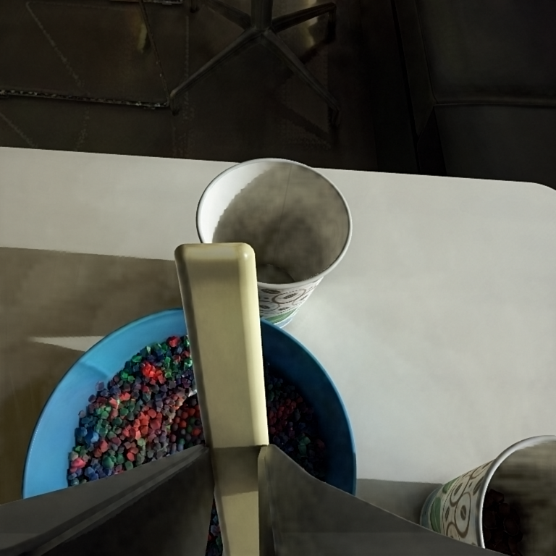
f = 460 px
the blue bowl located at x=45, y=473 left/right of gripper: left
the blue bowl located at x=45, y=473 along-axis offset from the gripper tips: 10.6 cm
